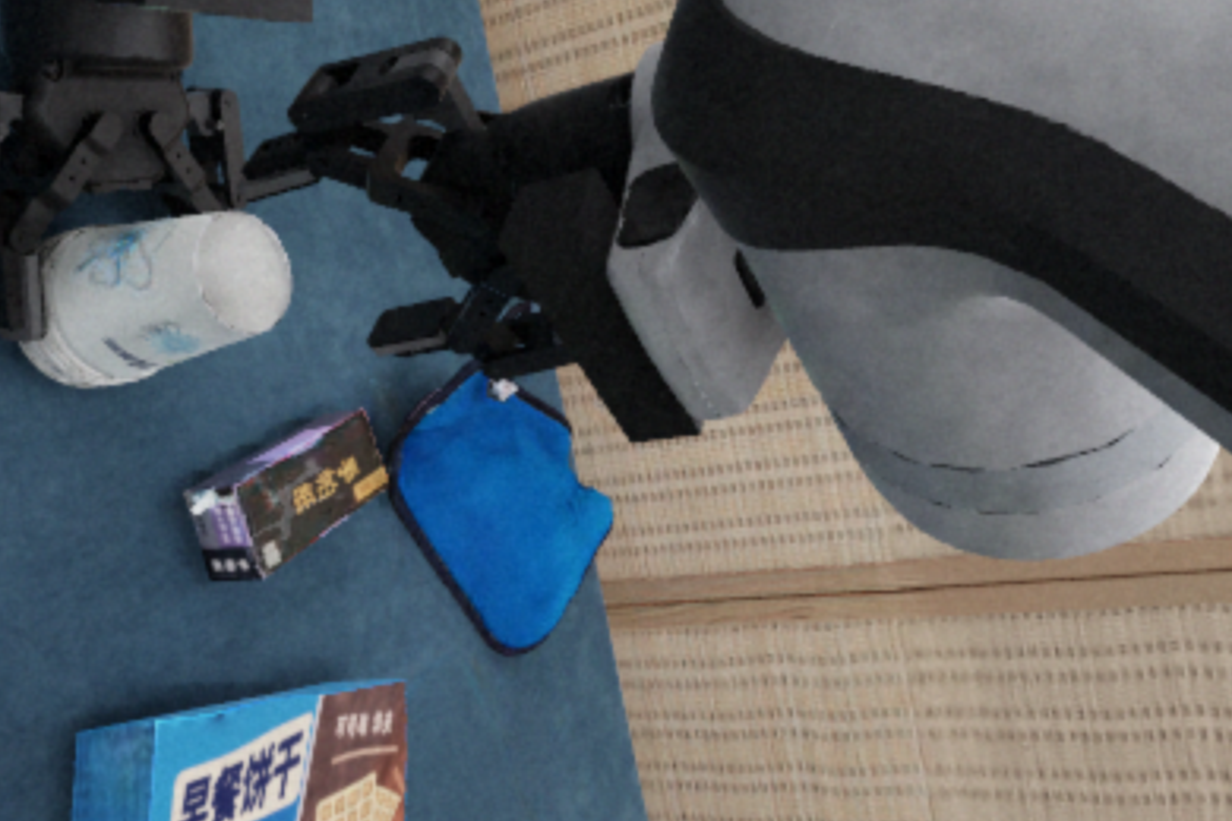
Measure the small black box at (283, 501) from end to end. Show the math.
True span ≈ 11.2 cm
Endpoints: (202, 546), (378, 449)
Span in the image = √((378 - 202)² + (546 - 449)²) = 201 px
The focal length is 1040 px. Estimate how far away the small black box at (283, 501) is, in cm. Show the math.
Depth = focal length · true span / span in the image = 1040 · 11.2 / 201 = 58.0 cm
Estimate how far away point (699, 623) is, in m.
1.197
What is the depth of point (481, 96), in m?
0.819
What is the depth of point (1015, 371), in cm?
19.2
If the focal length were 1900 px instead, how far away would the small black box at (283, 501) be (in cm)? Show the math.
Depth = focal length · true span / span in the image = 1900 · 11.2 / 201 = 105.9 cm
